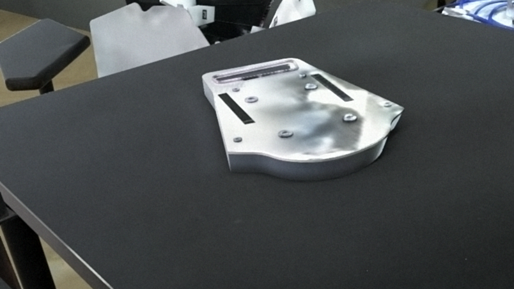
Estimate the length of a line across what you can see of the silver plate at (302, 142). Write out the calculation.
Physical span ≈ 18.0 cm
Edge pixels: (221, 134), (394, 103)
Span in pixels = √((394 - 221)² + (134 - 103)²) = 176 px
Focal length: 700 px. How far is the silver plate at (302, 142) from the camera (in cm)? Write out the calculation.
Distance from the camera = focal length · physical span / span in pixels = 700 · 18.0 / 176 = 71.6 cm
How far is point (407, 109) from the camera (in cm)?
76.6
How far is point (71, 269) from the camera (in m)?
1.852
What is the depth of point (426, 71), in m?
0.863
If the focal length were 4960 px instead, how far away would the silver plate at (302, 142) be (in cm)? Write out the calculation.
Distance from the camera = focal length · physical span / span in pixels = 4960 · 18.0 / 176 = 507.3 cm
